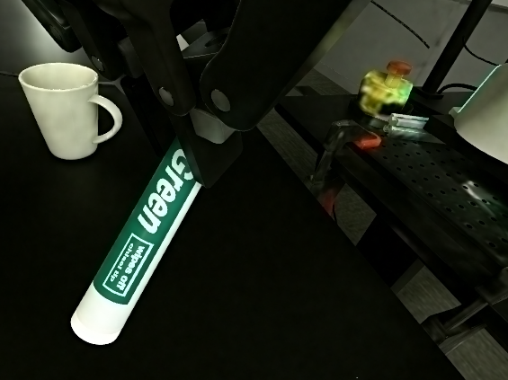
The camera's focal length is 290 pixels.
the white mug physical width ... 0.08 m.
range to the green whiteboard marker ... 0.10 m.
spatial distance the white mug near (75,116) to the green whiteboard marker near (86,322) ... 0.30 m.
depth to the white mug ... 0.35 m.
